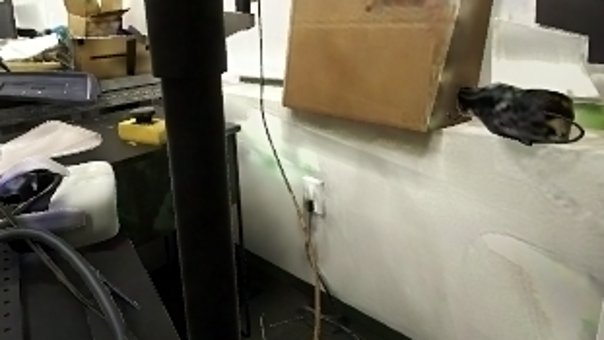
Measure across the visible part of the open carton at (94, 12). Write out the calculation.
Real span ≈ 22.8 cm
Edges: (68, 12), (126, 12)
Span in pixels = 126 − 68 = 58 px
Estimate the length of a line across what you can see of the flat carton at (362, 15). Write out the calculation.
Real span ≈ 57.8 cm
Edges: (291, 3), (487, 38)
Span in pixels = √((487 − 291)² + (38 − 3)²) = 199 px
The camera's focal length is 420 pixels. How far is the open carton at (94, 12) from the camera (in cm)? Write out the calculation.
Distance from the camera = focal length × real span / span in pixels = 420 × 22.8 / 58 = 165.1 cm
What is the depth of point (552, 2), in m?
1.006
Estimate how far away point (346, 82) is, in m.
1.230
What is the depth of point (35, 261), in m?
0.568
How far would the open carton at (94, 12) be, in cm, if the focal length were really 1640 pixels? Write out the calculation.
Distance from the camera = focal length × real span / span in pixels = 1640 × 22.8 / 58 = 644.7 cm
